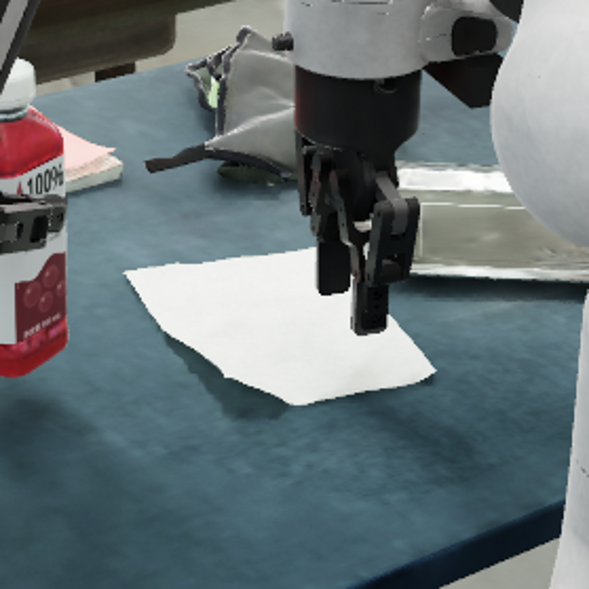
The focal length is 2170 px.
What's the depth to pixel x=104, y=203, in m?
1.62
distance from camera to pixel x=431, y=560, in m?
1.22
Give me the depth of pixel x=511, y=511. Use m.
1.26
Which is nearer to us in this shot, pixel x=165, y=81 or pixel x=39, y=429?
pixel x=39, y=429
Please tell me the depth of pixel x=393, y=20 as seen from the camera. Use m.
1.22
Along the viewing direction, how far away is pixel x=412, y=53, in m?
1.24
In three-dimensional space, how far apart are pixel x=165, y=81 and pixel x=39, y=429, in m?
0.57
